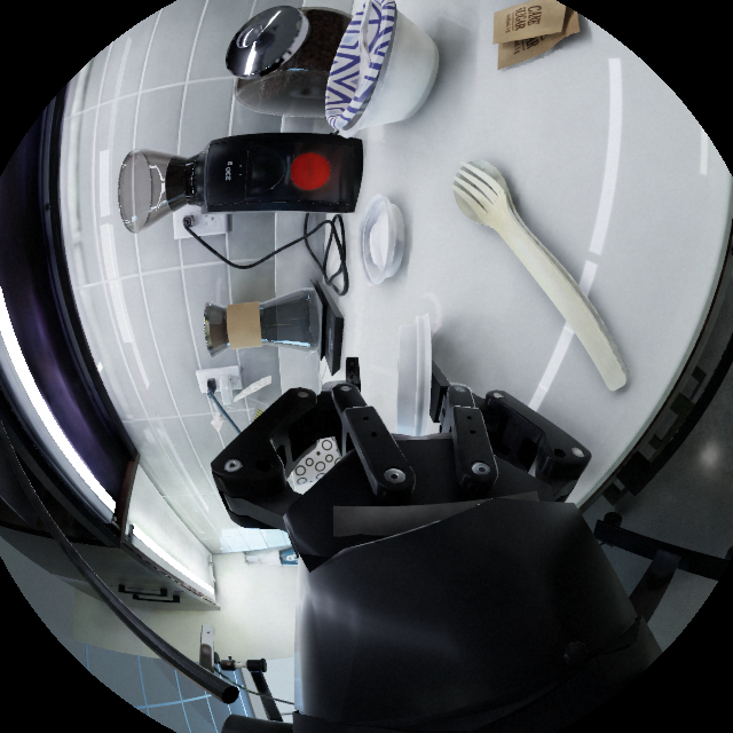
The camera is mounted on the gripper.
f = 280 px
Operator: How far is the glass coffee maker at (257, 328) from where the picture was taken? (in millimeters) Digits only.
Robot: 488
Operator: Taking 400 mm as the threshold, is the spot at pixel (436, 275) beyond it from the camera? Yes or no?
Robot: no
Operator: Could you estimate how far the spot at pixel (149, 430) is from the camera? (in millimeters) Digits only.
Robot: 650
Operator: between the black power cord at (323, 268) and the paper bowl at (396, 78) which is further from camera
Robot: black power cord
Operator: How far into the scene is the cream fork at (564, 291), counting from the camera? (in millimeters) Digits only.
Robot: 96
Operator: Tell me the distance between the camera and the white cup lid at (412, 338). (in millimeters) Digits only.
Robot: 167
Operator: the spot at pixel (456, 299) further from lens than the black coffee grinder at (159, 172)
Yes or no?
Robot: no
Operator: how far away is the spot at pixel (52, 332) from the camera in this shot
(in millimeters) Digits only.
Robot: 335
